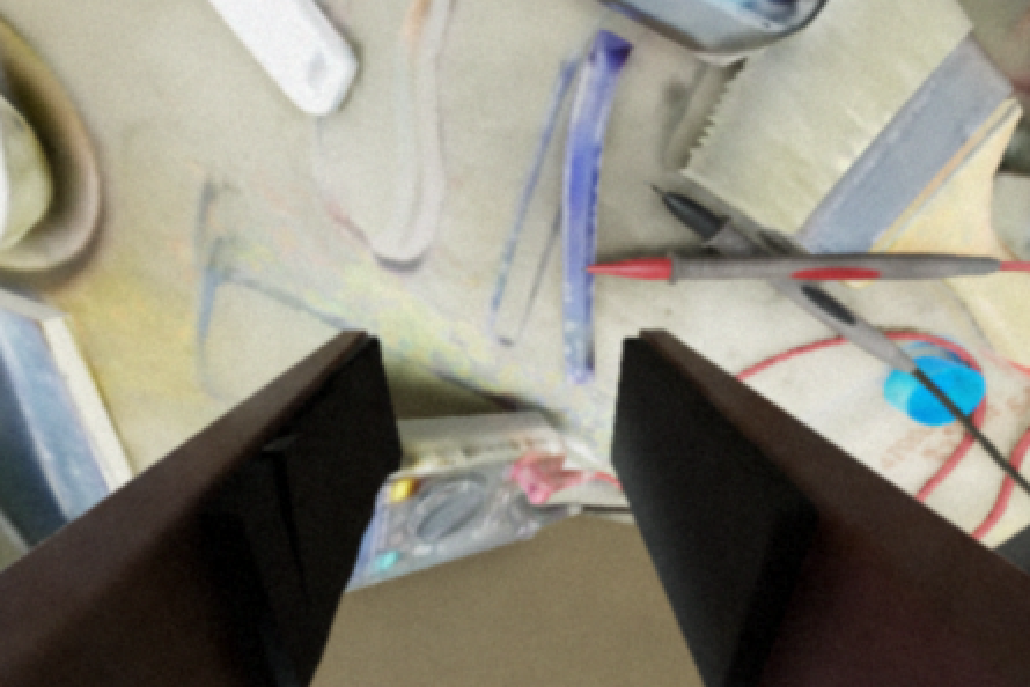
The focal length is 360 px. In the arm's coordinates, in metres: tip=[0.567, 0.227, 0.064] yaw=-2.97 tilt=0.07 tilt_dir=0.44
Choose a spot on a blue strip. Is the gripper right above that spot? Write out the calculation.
Blue strip: at (586, 172)
Spot straight below the gripper: (516, 271)
Gap right in the image ≈ 0.029 m
Gap up in the image ≈ 0.043 m
Image right, in the arm's axes = (cos(yaw), sin(yaw)) = (cos(-2.97), sin(-2.97)) = (-0.985, -0.171)
Image up, in the arm's axes = (-sin(yaw), cos(yaw)) = (0.171, -0.985)
Move = gap right × image right + gap up × image up = 0.029 × (-0.985, -0.171) + 0.043 × (0.171, -0.985) = (-0.021, -0.047) m
New position = tip + move = (0.567, 0.227) + (-0.021, -0.047) = (0.546, 0.180) m
Distance to move = √((-0.021)² + (-0.047)²) = 0.051 m
Lined up (within 0.02 m)? 0.051 ≥ 0.02, so no
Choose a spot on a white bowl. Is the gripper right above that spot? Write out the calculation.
White bowl: at (15, 163)
Spot straight below the gripper: (516, 271)
Gap right in the image ≈ -0.205 m
Gap up in the image ≈ 0.048 m
Image right, in the arm's axes = (cos(yaw), sin(yaw)) = (cos(-2.97), sin(-2.97)) = (-0.985, -0.171)
Image up, in the arm's axes = (-sin(yaw), cos(yaw)) = (0.171, -0.985)
Move = gap right × image right + gap up × image up = -0.205 × (-0.985, -0.171) + 0.048 × (0.171, -0.985) = (0.210, -0.012) m
New position = tip + move = (0.567, 0.227) + (0.210, -0.012) = (0.777, 0.215) m
Distance to move = √(0.210² + (-0.012)²) = 0.210 m
Lined up (within 0.02 m)? 0.210 ≥ 0.02, so no
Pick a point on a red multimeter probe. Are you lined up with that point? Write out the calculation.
Red multimeter probe: at (845, 260)
Spot straight below the gripper: (516, 271)
Gap right in the image ≈ 0.124 m
Gap up in the image ≈ 0.010 m
Image right, in the arm's axes = (cos(yaw), sin(yaw)) = (cos(-2.97), sin(-2.97)) = (-0.985, -0.171)
Image up, in the arm's axes = (-sin(yaw), cos(yaw)) = (0.171, -0.985)
Move = gap right × image right + gap up × image up = 0.124 × (-0.985, -0.171) + 0.010 × (0.171, -0.985) = (-0.120, -0.031) m
New position = tip + move = (0.567, 0.227) + (-0.120, -0.031) = (0.447, 0.196) m
Distance to move = √((-0.120)² + (-0.031)²) = 0.124 m
Lined up (within 0.02 m)? 0.124 ≥ 0.02, so no
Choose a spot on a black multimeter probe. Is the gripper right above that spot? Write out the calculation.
Black multimeter probe: at (845, 329)
Spot straight below the gripper: (516, 271)
Gap right in the image ≈ 0.141 m
Gap up in the image ≈ -0.020 m
Image right, in the arm's axes = (cos(yaw), sin(yaw)) = (cos(-2.97), sin(-2.97)) = (-0.985, -0.171)
Image up, in the arm's axes = (-sin(yaw), cos(yaw)) = (0.171, -0.985)
Move = gap right × image right + gap up × image up = 0.141 × (-0.985, -0.171) + (-0.020) × (0.171, -0.985) = (-0.142, -0.004) m
New position = tip + move = (0.567, 0.227) + (-0.142, -0.004) = (0.425, 0.223) m
Distance to move = √((-0.142)² + (-0.004)²) = 0.142 m
Lined up (within 0.02 m)? 0.142 ≥ 0.02, so no
